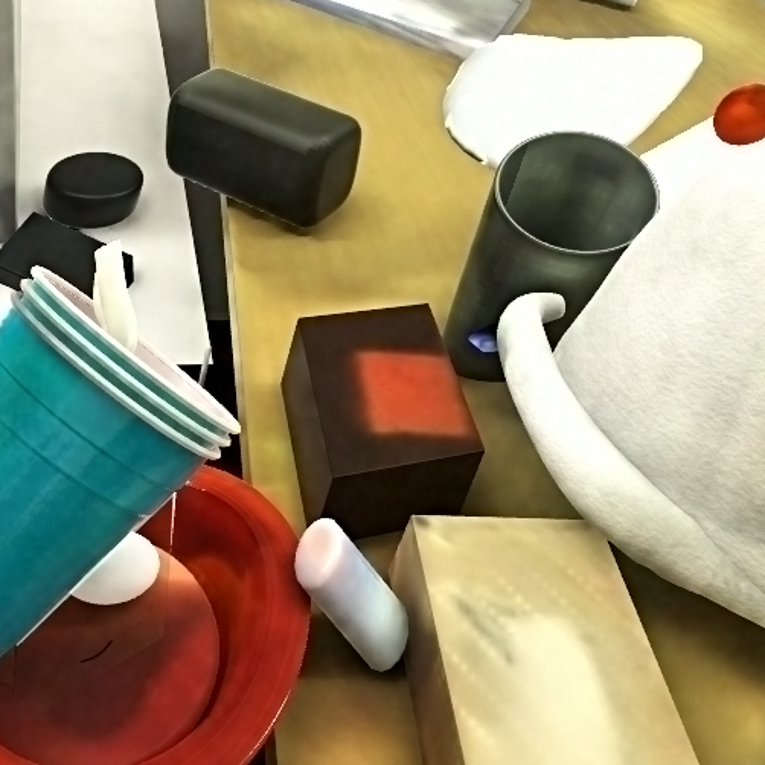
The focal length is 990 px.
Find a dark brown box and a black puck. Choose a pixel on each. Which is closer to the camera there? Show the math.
Dark brown box: at (395, 465), depth ≈ 45.3 cm
Black puck: at (76, 198), depth ≈ 82.9 cm
Depths: 45.3 < 82.9
Answer: dark brown box
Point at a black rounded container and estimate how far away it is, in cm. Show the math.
Location: (227, 119)
Edges: (167, 110), (353, 182)
Apparent span = sqrt((353 - 167)^2 + (182 - 110)^2) = 199 px
Physical span ≈ 13.8 cm
Depth = focal length * physical span / apparent span = 990 * 13.8 / 199 = 68.7 cm
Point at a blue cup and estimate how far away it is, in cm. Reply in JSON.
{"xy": [63, 360], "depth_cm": 31.8}
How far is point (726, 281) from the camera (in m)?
0.41
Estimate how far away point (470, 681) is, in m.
0.37
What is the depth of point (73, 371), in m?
0.32
